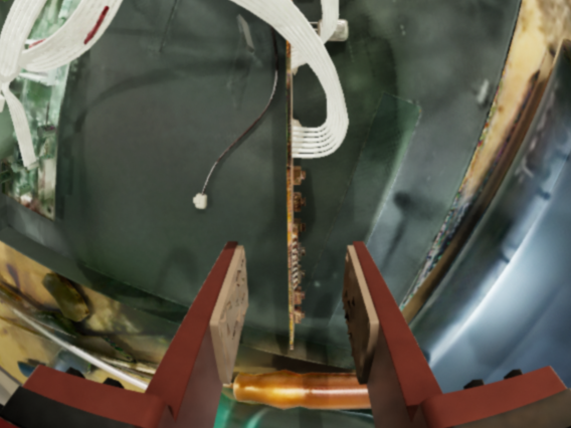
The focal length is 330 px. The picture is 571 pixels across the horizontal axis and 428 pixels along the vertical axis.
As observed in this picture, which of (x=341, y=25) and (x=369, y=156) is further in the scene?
(x=369, y=156)

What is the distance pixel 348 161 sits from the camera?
11.9cm

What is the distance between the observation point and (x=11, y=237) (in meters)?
0.14

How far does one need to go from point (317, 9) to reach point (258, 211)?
8.0 centimetres

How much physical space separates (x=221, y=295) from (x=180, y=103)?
0.246 feet

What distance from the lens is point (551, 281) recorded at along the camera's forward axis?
0.390ft

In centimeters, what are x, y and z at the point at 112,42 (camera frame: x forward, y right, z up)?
(10.5, -7.0, 6.7)

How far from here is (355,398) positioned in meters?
0.13

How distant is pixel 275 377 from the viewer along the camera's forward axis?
0.14 metres

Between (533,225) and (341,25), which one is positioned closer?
(341,25)

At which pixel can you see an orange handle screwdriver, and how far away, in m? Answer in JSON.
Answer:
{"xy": [345, 396], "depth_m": 0.134}

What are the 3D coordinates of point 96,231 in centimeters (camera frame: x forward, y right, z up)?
(13.7, -9.0, -1.0)

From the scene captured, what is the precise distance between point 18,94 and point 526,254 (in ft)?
0.83

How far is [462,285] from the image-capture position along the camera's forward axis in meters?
0.14

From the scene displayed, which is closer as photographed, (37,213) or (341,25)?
(341,25)

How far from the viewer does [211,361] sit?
6.8 centimetres

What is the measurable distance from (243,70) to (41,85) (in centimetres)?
9.2

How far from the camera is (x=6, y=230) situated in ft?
0.45
